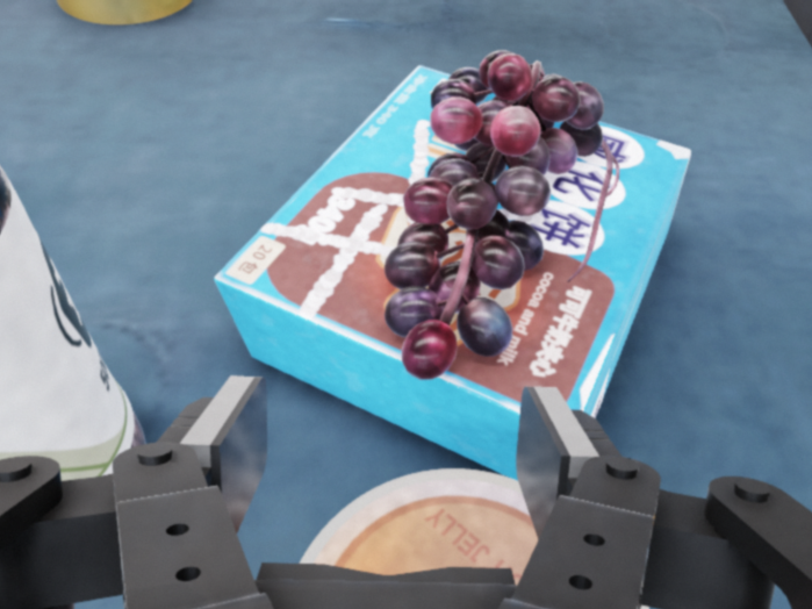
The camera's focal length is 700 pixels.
To reach the dark red grapes at <438, 196>, the hand has to go right.
The left/right displacement of the spot at pixel <611, 346> relative to the tool tip is 7.3 centimetres right.
The sideways correction needed to align the end effector with the spot at pixel <418, 320> is 0.7 centimetres right.
Moving straight along its axis, the tool tip reaches the level of the dark red grapes at <438, 196> after 10.6 centimetres.
I need to move sideways to line up with the spot at pixel <710, 422>, and the move is 12.5 centimetres right.
